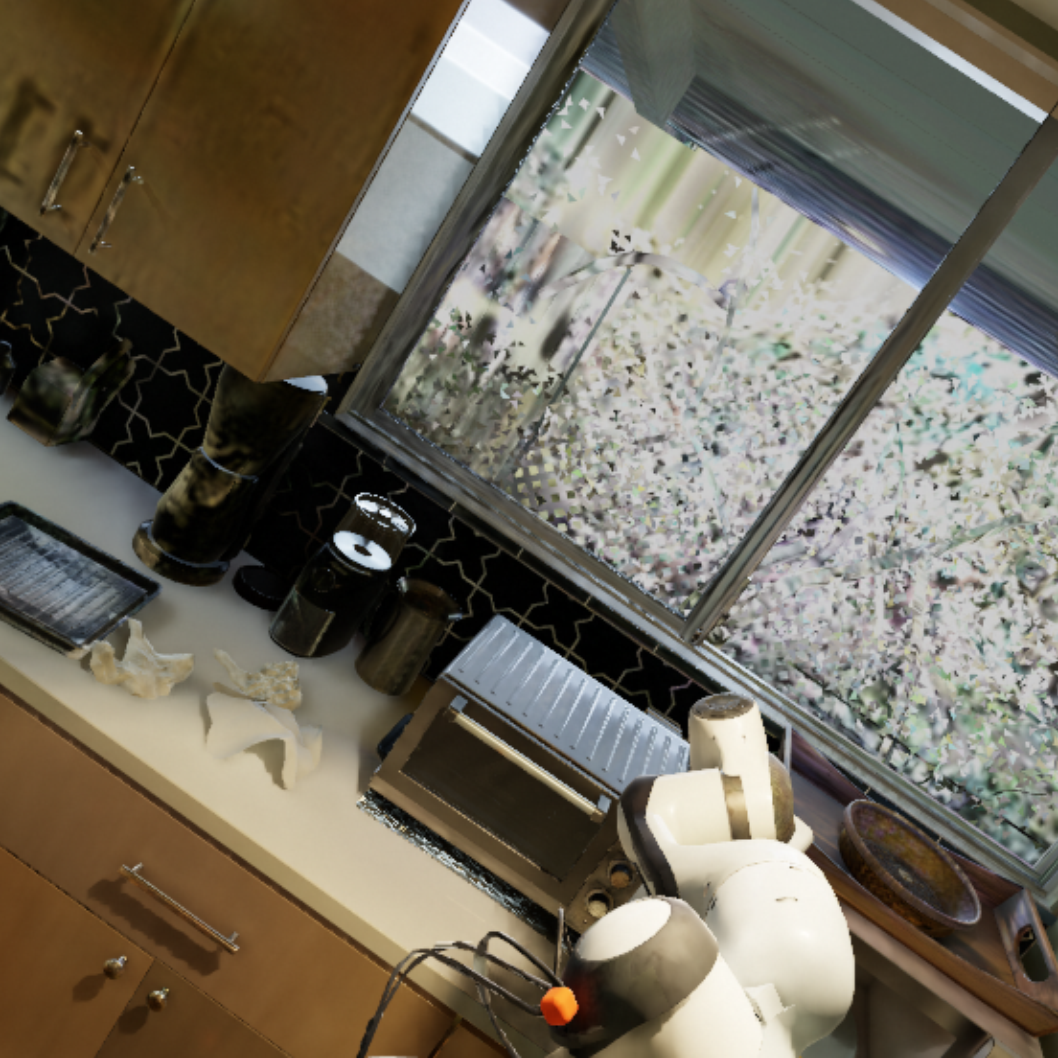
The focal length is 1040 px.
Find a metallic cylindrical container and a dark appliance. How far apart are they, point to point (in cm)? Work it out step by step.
Metallic cylindrical container: at (393, 660), depth ≈ 185.0 cm
Dark appliance: at (196, 528), depth ≈ 177.3 cm
Gap across the image ≈ 40.0 cm
Depth gap = 185.0 - 177.3 = 7.7 cm
Distance = sqrt(gap across the image^2 + depth gap^2) = sqrt(40.0^2 + 7.7^2) = 40.7 cm
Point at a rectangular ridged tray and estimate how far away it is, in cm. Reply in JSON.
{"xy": [54, 591], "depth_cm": 156.4}
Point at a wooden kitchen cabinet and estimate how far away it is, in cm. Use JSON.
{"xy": [322, 1005], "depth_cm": 141.5}
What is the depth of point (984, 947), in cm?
163.1
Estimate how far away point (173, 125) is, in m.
1.508
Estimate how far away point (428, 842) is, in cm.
158.5
